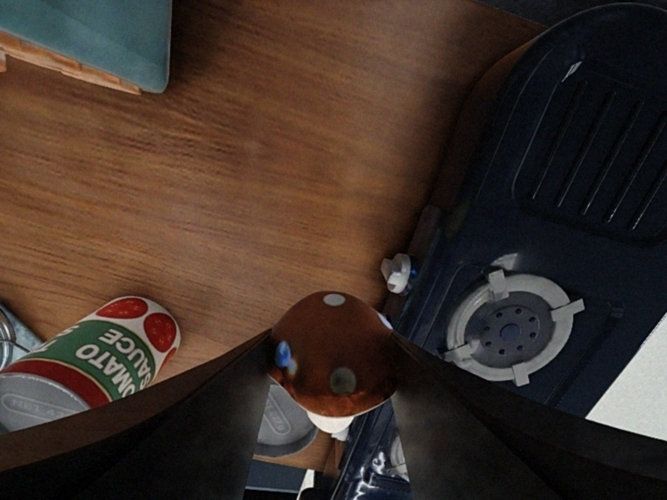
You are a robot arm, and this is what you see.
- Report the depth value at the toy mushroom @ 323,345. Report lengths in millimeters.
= 84
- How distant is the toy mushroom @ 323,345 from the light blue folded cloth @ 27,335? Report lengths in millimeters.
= 280
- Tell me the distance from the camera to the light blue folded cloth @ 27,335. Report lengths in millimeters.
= 216
